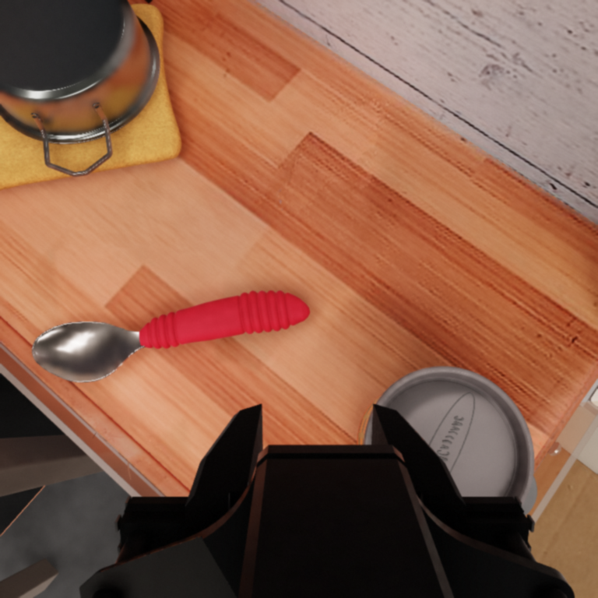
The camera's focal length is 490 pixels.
Cam-frame fingertip up/down to face the yellow towel @ <156, 137>:
up
the yellow towel @ <156, 137> sideways distance from gripper (millimetres; positive means right):
-88
delta to the spot at <108, 65> (gripper frame) (millimetres; positive means right and down and forward):
[-105, -142, +127]
hand lateral shift for the spoon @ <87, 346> (millimetres; count right as positive):
-119
the spot at <147, 323> distance (gripper tips) (millimetres):
127
the spot at <150, 114> vertical offset from gripper line, gripper frame (millimetres; positive means down):
-120
